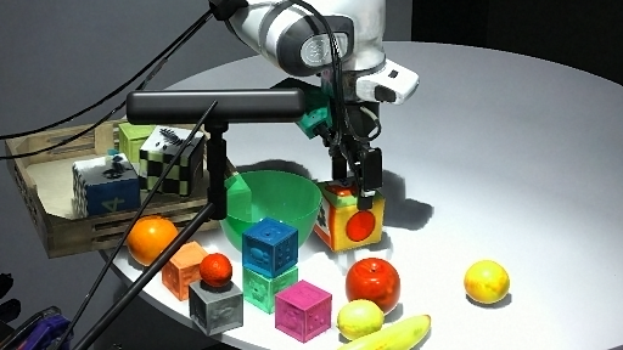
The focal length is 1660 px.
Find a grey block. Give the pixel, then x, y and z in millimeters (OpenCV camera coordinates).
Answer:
(206, 310), at (-136, 175, 2149)

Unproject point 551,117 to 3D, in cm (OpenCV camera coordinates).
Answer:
(39.5, -9.5, 273.5)

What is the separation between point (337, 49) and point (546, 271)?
484mm

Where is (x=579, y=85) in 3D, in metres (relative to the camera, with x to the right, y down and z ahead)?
(0.458, -0.153, 2.840)

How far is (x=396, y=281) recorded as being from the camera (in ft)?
7.162

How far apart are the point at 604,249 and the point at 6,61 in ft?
3.604

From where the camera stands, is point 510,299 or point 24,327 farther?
point 510,299

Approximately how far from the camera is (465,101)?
2.781 m

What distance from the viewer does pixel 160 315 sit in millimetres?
3288

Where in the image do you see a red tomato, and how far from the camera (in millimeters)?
(375, 288), 2168 millimeters

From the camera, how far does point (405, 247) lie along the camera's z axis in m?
2.373

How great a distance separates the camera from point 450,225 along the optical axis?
2428mm

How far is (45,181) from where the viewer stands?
2.515 m

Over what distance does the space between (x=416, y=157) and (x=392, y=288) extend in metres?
0.469

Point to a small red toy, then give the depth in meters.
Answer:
(214,274), 2.151 meters

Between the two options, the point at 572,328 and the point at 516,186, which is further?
the point at 516,186

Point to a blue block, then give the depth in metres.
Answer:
(279, 255), 2.191 metres

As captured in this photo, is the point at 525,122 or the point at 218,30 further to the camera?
the point at 218,30

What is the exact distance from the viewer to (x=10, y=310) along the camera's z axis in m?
2.270

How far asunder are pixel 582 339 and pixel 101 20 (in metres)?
1.147

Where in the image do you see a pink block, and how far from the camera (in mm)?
(295, 319), 2156 mm

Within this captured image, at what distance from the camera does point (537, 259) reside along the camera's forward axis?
7.709ft
